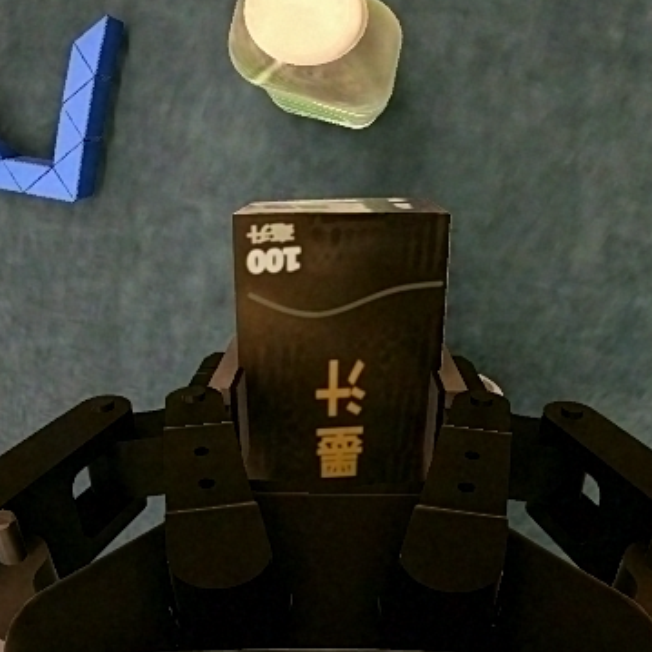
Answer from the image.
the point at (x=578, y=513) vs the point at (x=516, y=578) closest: the point at (x=516, y=578)
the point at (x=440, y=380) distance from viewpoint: 12.7 centimetres
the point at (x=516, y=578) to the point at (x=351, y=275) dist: 7.6 centimetres
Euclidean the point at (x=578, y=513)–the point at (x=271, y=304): 8.1 centimetres
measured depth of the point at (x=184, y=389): 11.6 centimetres
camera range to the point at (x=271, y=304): 12.8 centimetres
